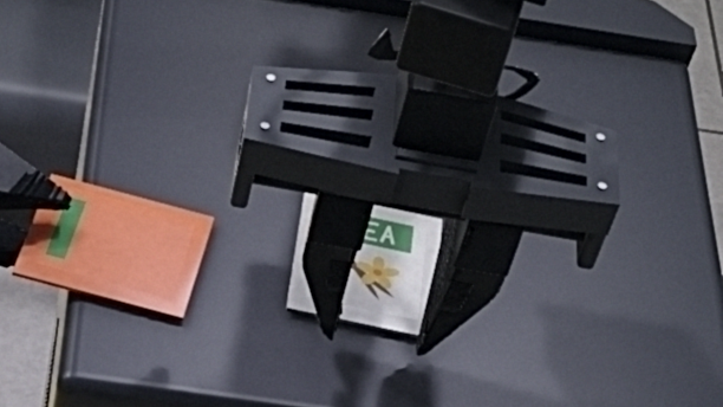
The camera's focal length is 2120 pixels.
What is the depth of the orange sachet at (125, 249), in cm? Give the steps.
True span ≈ 7.4 cm
Edges: (31, 224), (198, 269)
Apparent span = √((198 - 31)² + (269 - 224)²) = 173 px
Distance = focal length · true span / apparent span = 2120 · 7.4 / 173 = 90.7 cm
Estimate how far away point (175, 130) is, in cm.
98.1
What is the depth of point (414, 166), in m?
0.801
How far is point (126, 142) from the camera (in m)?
0.970
